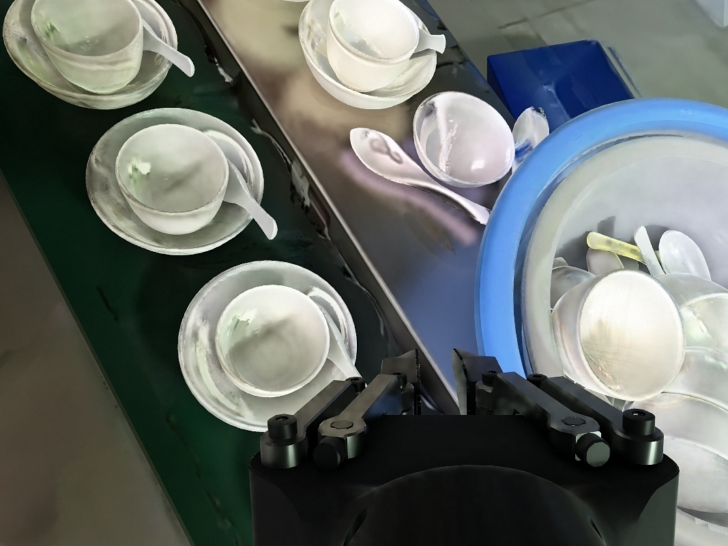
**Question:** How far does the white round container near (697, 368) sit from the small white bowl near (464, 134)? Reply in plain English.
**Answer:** The estimated distance from the white round container near (697, 368) to the small white bowl near (464, 134) is 257 mm.

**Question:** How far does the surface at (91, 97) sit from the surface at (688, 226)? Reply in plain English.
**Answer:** The estimated distance from the surface at (91, 97) to the surface at (688, 226) is 470 mm.

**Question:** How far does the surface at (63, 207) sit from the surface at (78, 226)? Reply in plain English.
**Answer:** The estimated distance from the surface at (63, 207) to the surface at (78, 226) is 18 mm.

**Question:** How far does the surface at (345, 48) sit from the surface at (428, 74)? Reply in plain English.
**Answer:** The estimated distance from the surface at (345, 48) to the surface at (428, 74) is 73 mm.

